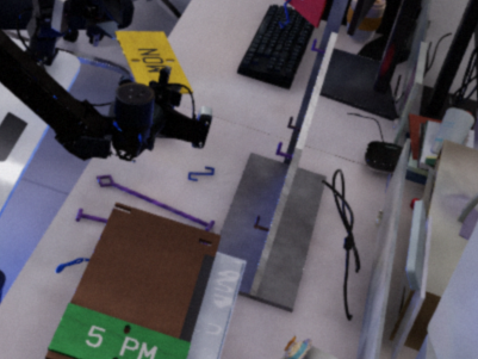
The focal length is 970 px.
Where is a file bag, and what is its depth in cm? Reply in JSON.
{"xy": [209, 338], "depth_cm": 147.0}
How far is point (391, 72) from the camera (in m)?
2.29
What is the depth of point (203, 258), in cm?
160.3
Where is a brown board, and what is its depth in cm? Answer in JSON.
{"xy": [173, 264], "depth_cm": 157.7}
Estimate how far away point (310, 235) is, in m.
1.86
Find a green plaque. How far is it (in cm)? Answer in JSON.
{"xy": [141, 350], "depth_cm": 140.8}
